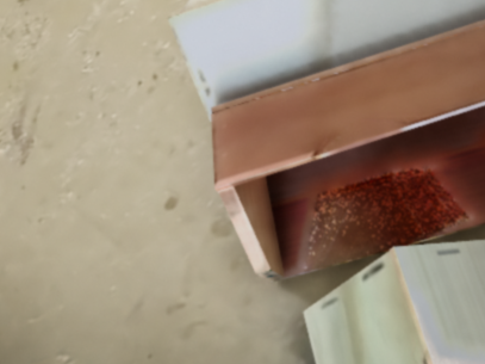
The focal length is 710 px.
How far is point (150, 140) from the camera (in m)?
0.32
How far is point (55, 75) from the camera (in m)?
0.35
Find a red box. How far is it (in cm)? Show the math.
Position in the image: (370, 179)
Opposite edges: (371, 56), (422, 242)
Size in pixels = √((422 - 371)² + (242 - 56)²) = 193 px
Real size ≈ 7.2 cm
Distance from the camera = focal length · real size / size in pixels = 710 · 7.2 / 193 = 26.5 cm
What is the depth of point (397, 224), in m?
0.27
